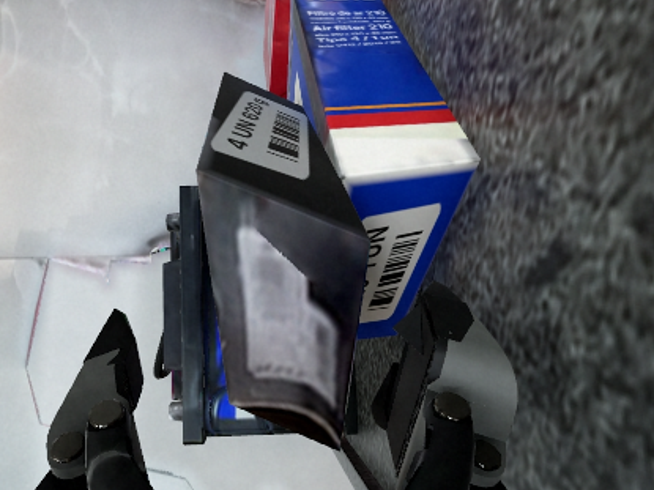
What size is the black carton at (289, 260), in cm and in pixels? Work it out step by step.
Physical size ≈ 16.8 cm
Endpoints: (266, 91), (315, 441)
Apparent size = √((315 - 266)² + (441 - 91)²) = 353 px
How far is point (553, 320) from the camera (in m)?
0.130
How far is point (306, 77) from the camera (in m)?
0.226
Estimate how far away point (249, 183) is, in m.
0.127
